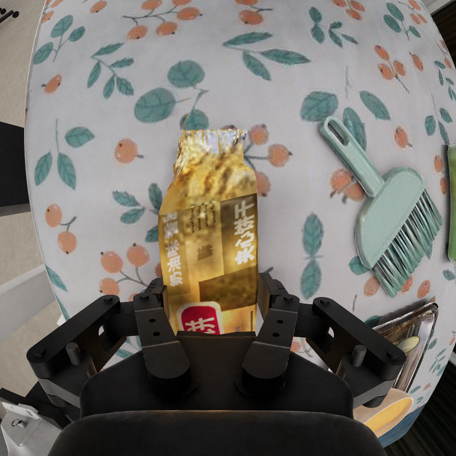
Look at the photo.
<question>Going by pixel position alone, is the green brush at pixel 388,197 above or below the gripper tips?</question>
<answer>above</answer>
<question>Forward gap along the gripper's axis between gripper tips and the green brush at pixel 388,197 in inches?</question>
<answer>1.1</answer>
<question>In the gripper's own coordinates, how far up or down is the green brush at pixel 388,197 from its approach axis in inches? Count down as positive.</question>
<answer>-2.5</answer>
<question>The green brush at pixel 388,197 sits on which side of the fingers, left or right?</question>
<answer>right</answer>
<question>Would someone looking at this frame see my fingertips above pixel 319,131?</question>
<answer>no</answer>
